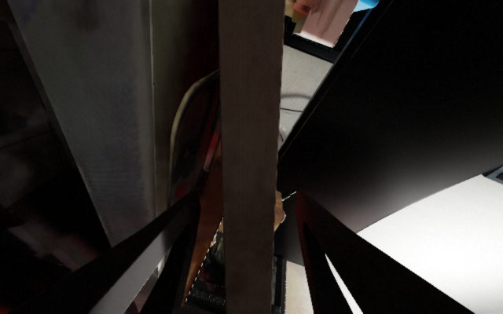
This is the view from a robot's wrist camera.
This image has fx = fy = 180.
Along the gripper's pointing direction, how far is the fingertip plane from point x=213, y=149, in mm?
85 mm
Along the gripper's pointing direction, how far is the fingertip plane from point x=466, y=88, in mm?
197 mm
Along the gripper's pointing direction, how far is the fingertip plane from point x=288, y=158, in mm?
294 mm
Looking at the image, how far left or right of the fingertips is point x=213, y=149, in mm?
Left 36 mm
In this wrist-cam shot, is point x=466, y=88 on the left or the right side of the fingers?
Right
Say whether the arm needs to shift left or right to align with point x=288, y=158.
Right
